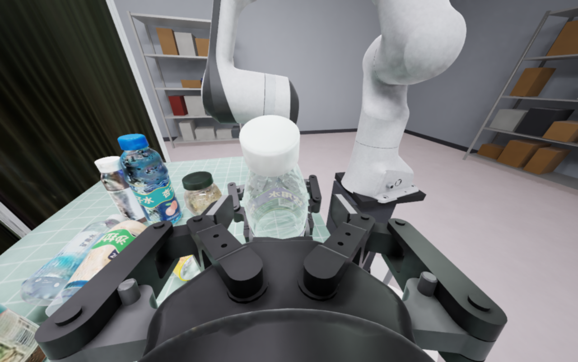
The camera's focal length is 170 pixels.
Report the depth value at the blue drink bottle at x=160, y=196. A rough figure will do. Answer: About 0.35 m.
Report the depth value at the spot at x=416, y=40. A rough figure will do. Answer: About 0.27 m.
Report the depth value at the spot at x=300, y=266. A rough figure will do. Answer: About 0.07 m.
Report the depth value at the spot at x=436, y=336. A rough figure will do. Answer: About 0.05 m.
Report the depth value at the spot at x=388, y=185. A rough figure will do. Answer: About 0.47 m.
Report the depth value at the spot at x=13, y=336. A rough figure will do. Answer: About 0.18 m.
